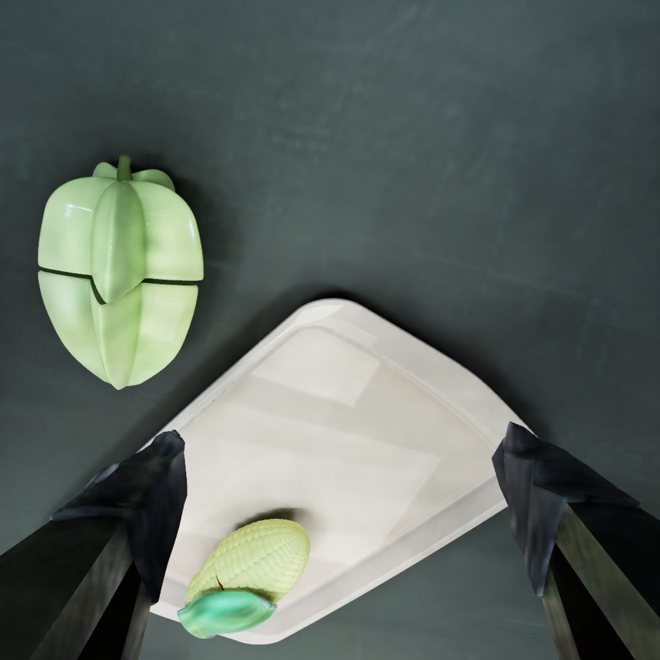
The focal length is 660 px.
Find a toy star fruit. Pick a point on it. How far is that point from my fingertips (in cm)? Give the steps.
Where the fingertips would meet: pixel (341, 442), depth: about 13.2 cm
Toy star fruit: pixel (104, 242), depth: about 18.1 cm
Forward = object depth - fingertip depth = 18.1 - 13.2 = 4.9 cm
Right of the fingertips: about -6.5 cm
Down from the fingertips: about -4.7 cm
Total distance = sqrt(forward^2 + right^2 + down^2) = sqrt(4.9^2 + (-6.5)^2 + (-4.7)^2) = 9.4 cm
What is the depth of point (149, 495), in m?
0.109
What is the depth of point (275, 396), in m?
0.274
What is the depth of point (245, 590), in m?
0.292
